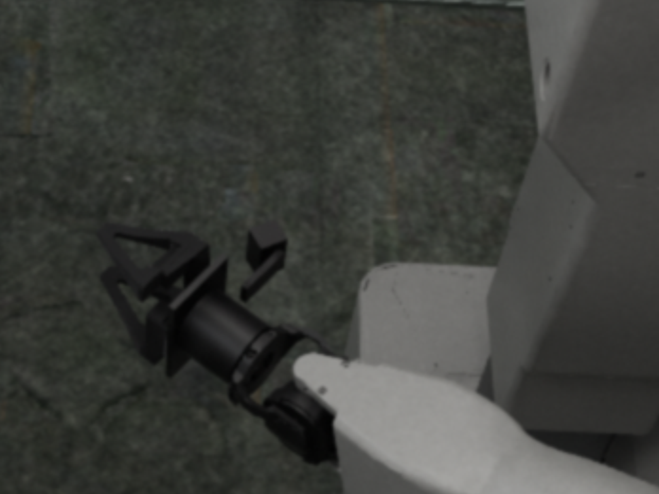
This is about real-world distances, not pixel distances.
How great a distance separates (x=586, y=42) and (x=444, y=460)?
1.006ft

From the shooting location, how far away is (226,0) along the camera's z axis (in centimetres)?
249.3

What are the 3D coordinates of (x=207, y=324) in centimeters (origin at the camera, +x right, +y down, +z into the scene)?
(-9.4, 6.0, 121.5)

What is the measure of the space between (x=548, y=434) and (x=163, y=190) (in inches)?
32.10

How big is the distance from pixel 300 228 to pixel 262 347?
3.472 ft

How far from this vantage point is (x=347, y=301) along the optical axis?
2.19m

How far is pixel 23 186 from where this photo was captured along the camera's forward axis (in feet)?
7.37

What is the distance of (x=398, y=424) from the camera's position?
1134 mm

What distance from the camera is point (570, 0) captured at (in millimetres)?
1140

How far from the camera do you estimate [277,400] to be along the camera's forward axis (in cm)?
118.1

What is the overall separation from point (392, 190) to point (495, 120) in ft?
0.69

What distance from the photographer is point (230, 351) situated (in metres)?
1.21

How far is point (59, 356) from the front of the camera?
209.1 centimetres

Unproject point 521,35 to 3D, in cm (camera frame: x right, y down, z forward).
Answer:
(29.6, -32.7, 251.2)

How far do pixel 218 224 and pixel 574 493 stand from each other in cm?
123.1

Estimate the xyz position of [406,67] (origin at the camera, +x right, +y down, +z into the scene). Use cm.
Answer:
(11.5, -27.3, 245.0)

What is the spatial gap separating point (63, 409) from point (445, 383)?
3.262ft

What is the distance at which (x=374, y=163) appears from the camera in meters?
2.34
